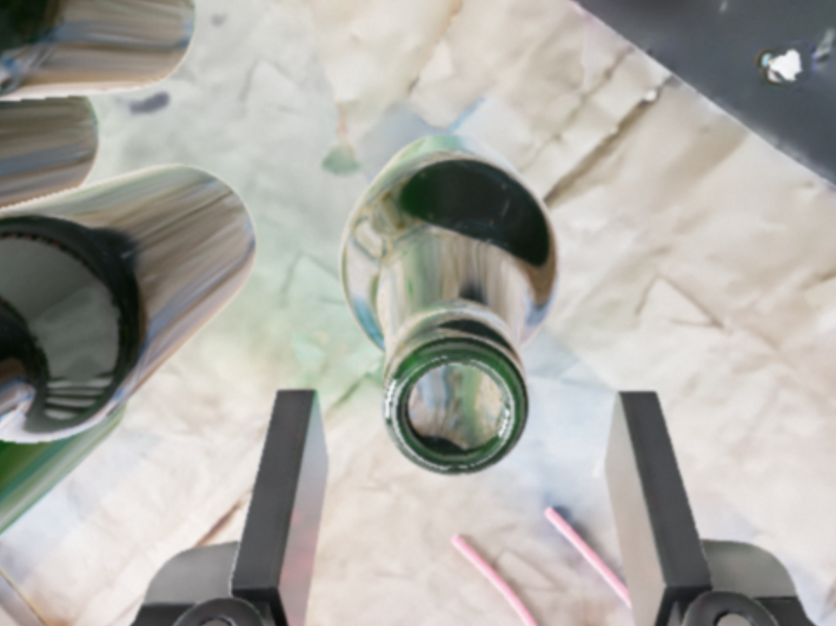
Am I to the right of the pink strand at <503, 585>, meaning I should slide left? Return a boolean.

False

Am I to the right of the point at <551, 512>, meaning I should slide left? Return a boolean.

False

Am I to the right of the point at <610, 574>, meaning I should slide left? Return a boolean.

False

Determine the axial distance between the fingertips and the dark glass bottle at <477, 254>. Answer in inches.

About 2.2 in

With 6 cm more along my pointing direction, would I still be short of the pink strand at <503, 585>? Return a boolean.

True

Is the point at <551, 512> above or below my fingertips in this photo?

Below

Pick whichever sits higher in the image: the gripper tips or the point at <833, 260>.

The point at <833, 260>

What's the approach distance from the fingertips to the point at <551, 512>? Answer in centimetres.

About 15.5 cm

